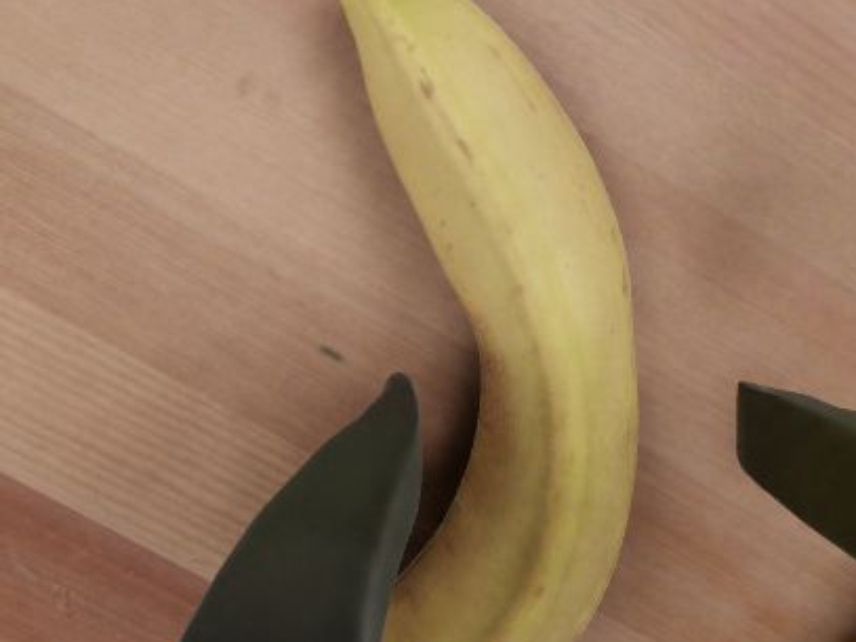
How far is the fingertip position from pixel [600, 632], in millimetres?
Roughly 78 millimeters.

